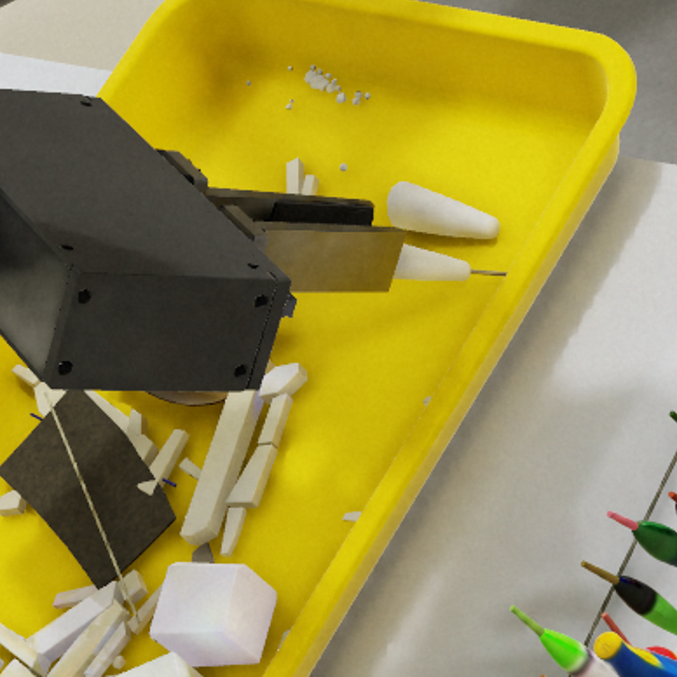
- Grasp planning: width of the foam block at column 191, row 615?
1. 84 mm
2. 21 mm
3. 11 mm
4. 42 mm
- 4
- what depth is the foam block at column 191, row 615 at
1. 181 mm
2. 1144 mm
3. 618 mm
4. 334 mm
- 2
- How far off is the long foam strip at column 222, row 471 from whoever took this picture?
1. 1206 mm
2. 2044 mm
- 1
